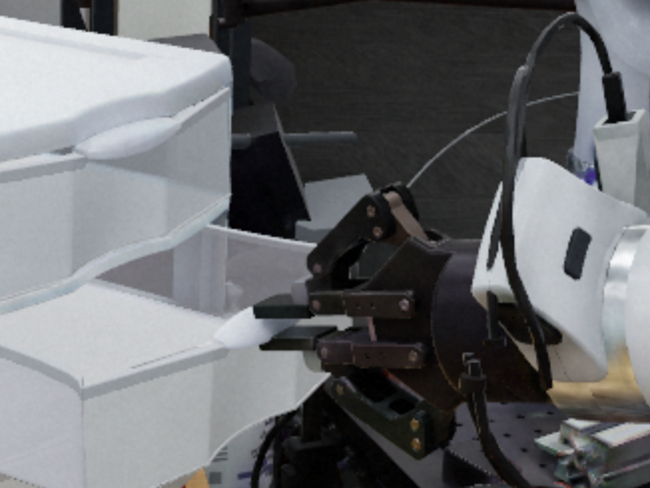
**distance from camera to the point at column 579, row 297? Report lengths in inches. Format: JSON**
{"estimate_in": 26.3}

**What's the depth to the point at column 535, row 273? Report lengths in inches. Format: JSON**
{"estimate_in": 25.8}

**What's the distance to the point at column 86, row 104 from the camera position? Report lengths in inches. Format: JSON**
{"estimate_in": 33.1}

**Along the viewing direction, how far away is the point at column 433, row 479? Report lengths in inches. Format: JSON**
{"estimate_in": 44.8}

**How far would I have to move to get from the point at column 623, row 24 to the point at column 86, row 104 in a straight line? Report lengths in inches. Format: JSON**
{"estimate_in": 17.0}

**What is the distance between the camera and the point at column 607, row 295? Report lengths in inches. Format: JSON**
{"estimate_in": 26.4}

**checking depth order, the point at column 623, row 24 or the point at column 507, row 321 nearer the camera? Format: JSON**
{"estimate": "point at column 507, row 321"}

